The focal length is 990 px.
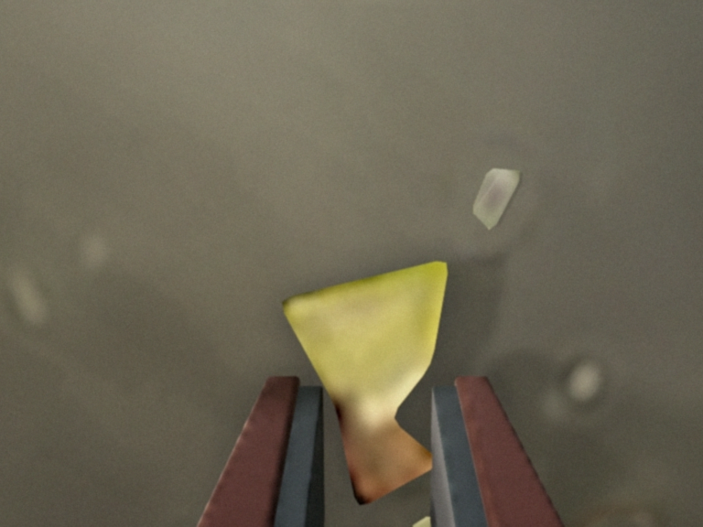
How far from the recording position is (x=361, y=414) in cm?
12.3

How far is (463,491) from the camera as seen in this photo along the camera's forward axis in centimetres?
9.9

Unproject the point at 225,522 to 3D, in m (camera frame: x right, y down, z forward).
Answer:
(-0.012, 0.024, 0.092)

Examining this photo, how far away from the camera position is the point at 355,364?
12.1 centimetres

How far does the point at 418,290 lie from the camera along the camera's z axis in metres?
0.12

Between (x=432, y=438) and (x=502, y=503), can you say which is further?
(x=432, y=438)

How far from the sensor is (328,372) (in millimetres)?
123

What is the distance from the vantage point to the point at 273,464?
0.10m

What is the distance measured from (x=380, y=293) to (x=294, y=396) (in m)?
0.02

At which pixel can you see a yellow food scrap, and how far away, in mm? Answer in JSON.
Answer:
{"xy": [373, 342], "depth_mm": 120}

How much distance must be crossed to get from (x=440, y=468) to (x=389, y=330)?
1.8 centimetres

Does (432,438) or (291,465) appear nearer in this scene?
(291,465)

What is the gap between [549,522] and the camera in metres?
0.09

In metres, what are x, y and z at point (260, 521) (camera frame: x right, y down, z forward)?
(-0.008, 0.024, 0.092)

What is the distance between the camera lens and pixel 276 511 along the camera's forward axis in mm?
95
